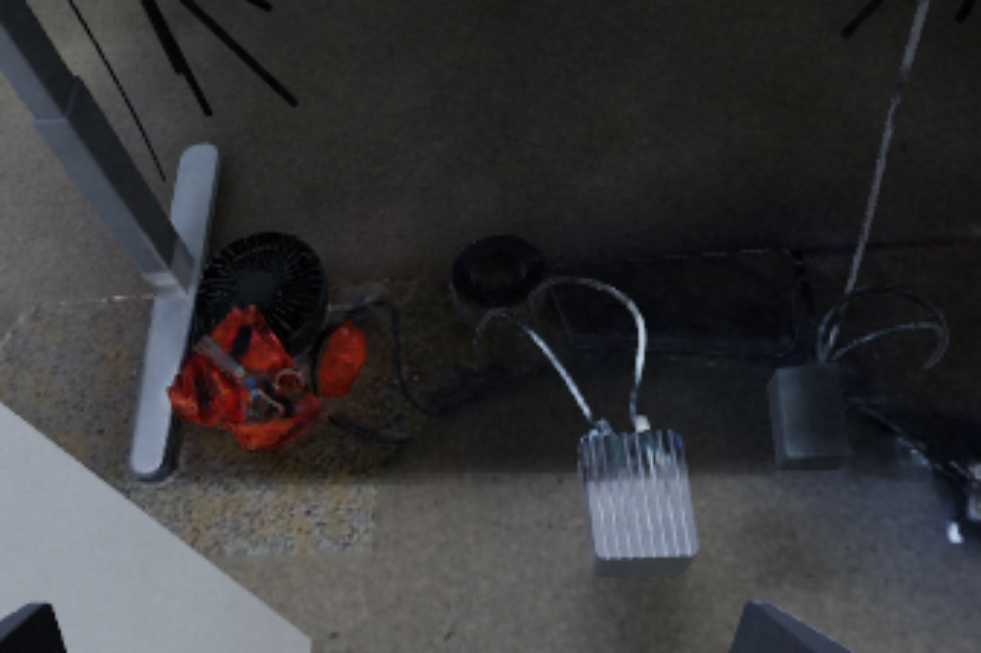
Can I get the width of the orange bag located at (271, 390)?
The orange bag located at (271, 390): about 17.0 centimetres.

